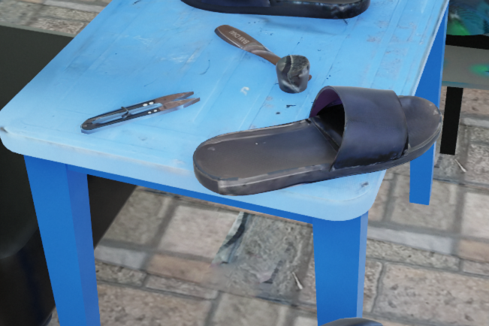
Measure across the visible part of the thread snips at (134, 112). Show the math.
Real size: about 13.0 cm
Endpoints: (80, 127), (188, 98)
Apparent size = sqrt((188 - 80)^2 + (127 - 98)^2) = 112 px
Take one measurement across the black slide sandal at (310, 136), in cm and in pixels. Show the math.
Real size: about 28.5 cm
Endpoints: (193, 158), (440, 112)
Apparent size = sqrt((440 - 193)^2 + (158 - 112)^2) = 251 px
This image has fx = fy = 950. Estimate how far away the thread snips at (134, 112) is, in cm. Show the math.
Distance = focal length * real size / apparent size = 950 * 13.0 / 112 = 110.3 cm
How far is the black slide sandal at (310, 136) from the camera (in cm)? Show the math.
Distance = focal length * real size / apparent size = 950 * 28.5 / 251 = 107.9 cm
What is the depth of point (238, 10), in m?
1.275
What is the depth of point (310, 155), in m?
1.009
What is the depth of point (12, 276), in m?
1.296
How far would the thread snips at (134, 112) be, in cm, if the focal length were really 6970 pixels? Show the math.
Distance = focal length * real size / apparent size = 6970 * 13.0 / 112 = 809.0 cm
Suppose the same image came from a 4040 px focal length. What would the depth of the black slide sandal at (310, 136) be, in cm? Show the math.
Distance = focal length * real size / apparent size = 4040 * 28.5 / 251 = 458.7 cm
